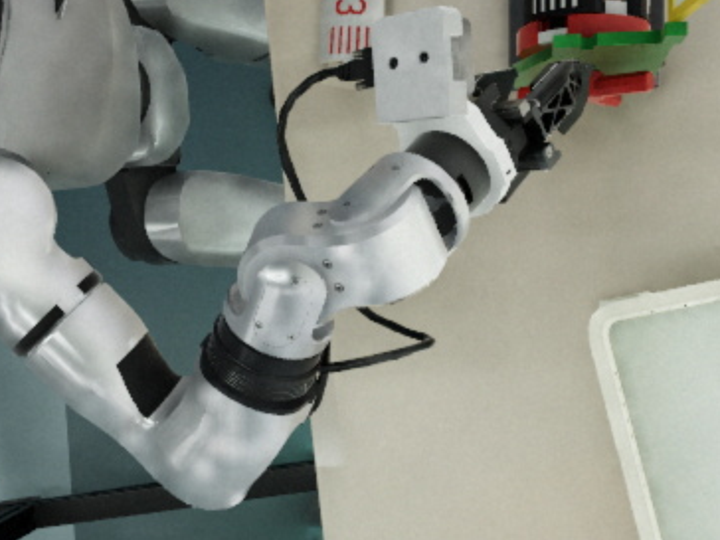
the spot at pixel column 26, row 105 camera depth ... 0.545 meters
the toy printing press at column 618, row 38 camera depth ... 0.600 meters
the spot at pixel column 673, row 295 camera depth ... 0.634 meters
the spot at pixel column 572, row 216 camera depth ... 0.749 meters
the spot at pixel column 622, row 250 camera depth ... 0.743 meters
